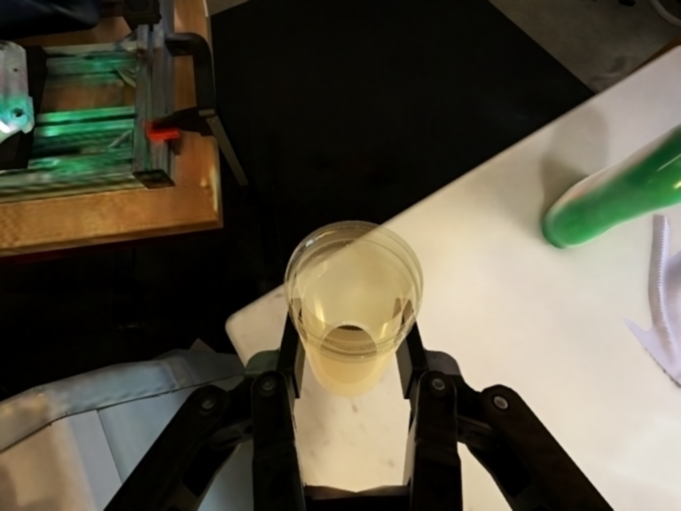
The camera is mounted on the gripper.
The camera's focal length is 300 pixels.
Which one is closer up, the clear container at (332, 304) or the green spray bottle at (587, 212)? The closer one is the clear container.
For this image, determine the depth of the point at (155, 53). (in cm) Around 46.4 cm.
Which one is more in the foreground, the point at (515, 326) or the point at (137, 447)? The nearer one is the point at (137, 447).
I need to know: is the point at (316, 48) nearer the camera than the point at (487, 169) is? Reply YES or NO. NO
Measure the clear container at (332, 304) to the green spray bottle at (587, 212), straight line. (in cm) Around 28.2 cm.
When you look at this picture and think about how far things are from the camera, which would you say is nearer, the point at (635, 506) or the point at (658, 291)? Closer: the point at (635, 506)
How far is the point at (658, 291) located from the point at (487, 169)? (in cm) Roughly 21.8 cm in a straight line.
